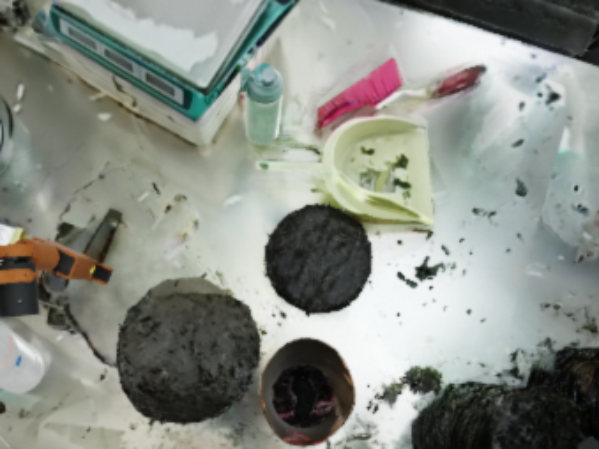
Of pixel 219,85 and pixel 516,7, which has the smaller depth?
Pixel 219,85.
Work out how far pixel 265,167 is from the camera's viewpoint.
1.32 m.
Has pixel 193,53 got more than 3 m of space between it and the camera? (yes/no)
No.
I'm wondering how far pixel 569,416 is from the green dustpan located at 396,181.
0.57 m.
Find the real distance, not the image one, between pixel 313,435 and pixel 193,53.
0.69 m.
